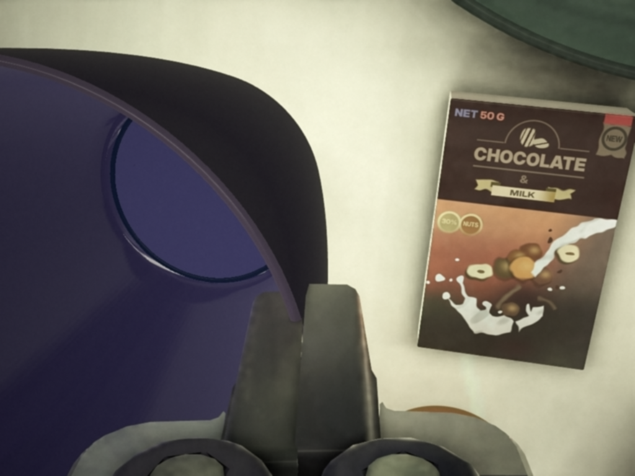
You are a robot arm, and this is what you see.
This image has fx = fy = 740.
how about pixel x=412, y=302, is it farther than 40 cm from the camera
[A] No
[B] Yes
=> [A]
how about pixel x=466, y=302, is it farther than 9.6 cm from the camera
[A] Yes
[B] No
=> [A]
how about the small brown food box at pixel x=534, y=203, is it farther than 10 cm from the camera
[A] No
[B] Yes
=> [B]
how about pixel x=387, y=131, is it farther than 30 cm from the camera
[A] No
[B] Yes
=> [A]
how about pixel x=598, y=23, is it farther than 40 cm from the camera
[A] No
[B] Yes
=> [A]
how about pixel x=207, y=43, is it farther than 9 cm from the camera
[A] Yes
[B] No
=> [A]
